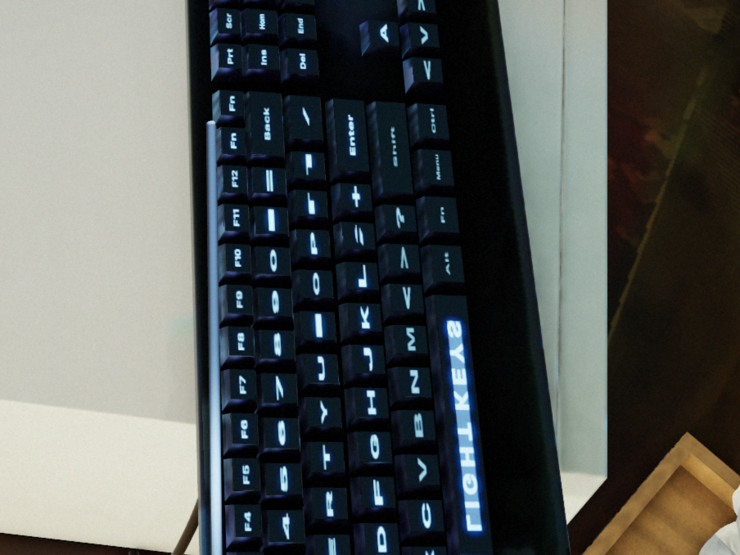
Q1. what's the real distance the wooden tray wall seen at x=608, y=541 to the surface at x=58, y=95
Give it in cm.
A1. 34.2

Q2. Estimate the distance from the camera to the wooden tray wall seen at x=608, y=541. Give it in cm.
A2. 78.0

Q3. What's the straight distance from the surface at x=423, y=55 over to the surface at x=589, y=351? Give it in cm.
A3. 14.2

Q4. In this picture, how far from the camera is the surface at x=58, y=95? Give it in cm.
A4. 67.7

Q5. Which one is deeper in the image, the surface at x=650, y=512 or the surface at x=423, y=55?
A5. surface at x=650, y=512

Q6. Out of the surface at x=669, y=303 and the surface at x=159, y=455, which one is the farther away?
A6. surface at x=669, y=303

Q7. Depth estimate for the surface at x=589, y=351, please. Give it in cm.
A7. 66.3

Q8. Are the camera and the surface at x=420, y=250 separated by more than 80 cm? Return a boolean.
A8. false

